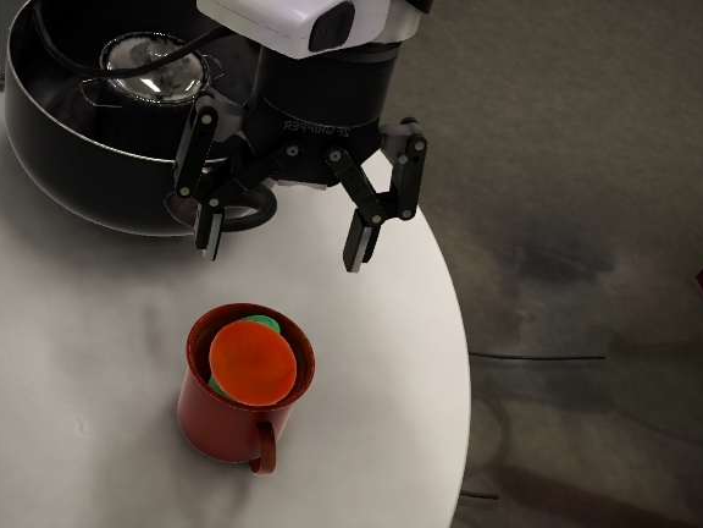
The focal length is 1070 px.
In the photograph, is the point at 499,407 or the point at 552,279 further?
the point at 552,279

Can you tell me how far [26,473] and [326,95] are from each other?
349 millimetres

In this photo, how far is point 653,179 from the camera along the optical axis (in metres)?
2.443

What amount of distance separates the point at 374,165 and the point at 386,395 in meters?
0.271

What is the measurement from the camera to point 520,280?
2096 millimetres

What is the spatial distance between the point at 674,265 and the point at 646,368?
1.059 feet

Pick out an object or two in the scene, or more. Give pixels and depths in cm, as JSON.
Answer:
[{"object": "orange ball", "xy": [249, 359], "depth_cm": 69.5}]

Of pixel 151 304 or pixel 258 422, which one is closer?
pixel 258 422

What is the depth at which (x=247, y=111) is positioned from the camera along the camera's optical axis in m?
0.610

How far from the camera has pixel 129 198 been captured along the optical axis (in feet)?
2.730

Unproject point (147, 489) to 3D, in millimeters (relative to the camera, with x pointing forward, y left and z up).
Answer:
(750, 142, -156)

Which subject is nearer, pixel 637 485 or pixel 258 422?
pixel 258 422

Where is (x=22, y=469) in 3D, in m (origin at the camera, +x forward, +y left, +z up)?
(0.735, 0.223, -0.139)

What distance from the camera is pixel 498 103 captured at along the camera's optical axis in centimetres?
246.9

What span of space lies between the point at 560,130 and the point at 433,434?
173.0cm

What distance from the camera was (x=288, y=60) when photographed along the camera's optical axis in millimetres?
570

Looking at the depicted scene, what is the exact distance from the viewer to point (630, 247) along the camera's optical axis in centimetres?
225.7

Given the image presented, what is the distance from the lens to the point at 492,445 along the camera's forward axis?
71.20 inches
